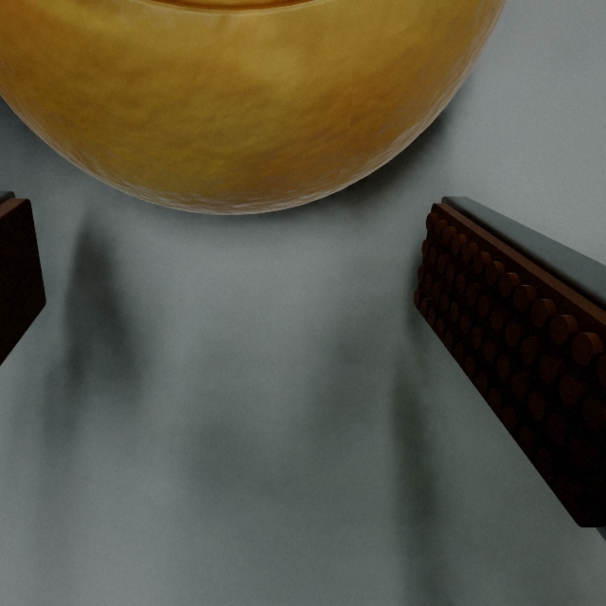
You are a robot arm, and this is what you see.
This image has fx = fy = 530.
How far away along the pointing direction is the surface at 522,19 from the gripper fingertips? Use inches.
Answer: around 1.7 in
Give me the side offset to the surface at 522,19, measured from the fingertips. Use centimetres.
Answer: right by 7.1 cm
